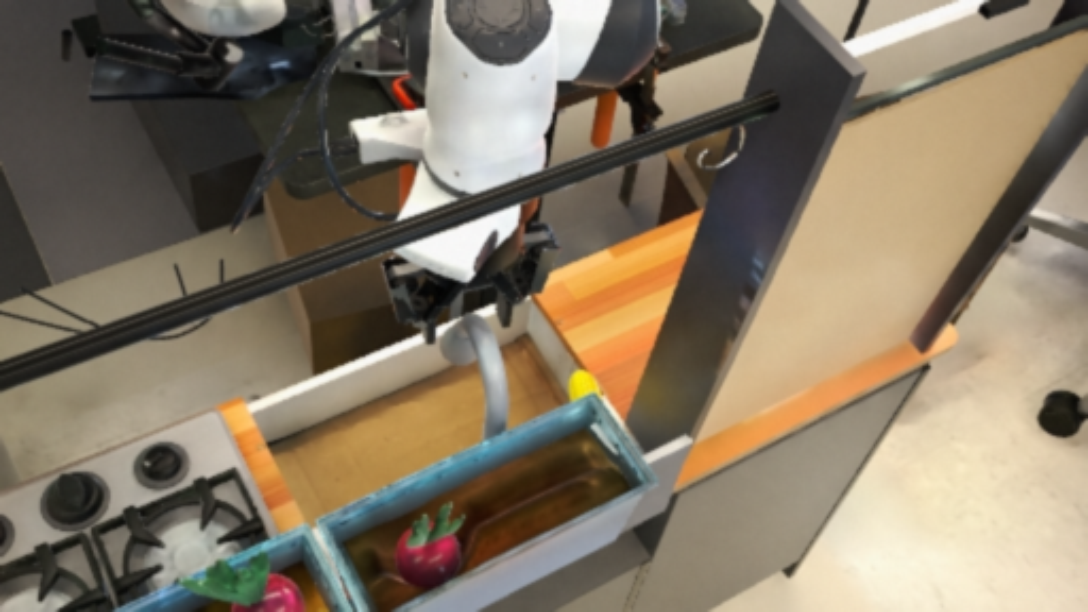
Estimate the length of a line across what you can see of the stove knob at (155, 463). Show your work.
True size ≈ 3.5 cm
Endpoints: (140, 463), (180, 463)
Size in the image = 180 − 140 = 40 px
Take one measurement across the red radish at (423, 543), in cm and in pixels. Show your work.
True size ≈ 4.6 cm
Endpoints: (399, 541), (458, 547)
Size in the image = √((458 − 399)² + (547 − 541)²) = 59 px
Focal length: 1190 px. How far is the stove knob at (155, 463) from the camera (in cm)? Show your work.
Depth = focal length × true size ÷ size in the image = 1190 × 3.5 ÷ 40 = 104.1 cm
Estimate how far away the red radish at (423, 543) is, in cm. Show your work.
Depth = focal length × true size ÷ size in the image = 1190 × 4.6 ÷ 59 = 92.8 cm
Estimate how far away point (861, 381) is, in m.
1.256
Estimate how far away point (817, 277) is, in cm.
101.3
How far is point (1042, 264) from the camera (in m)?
2.168
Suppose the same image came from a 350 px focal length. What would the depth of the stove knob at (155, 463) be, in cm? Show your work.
Depth = focal length × true size ÷ size in the image = 350 × 3.5 ÷ 40 = 30.6 cm
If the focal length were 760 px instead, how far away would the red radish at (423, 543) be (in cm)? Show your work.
Depth = focal length × true size ÷ size in the image = 760 × 4.6 ÷ 59 = 59.3 cm
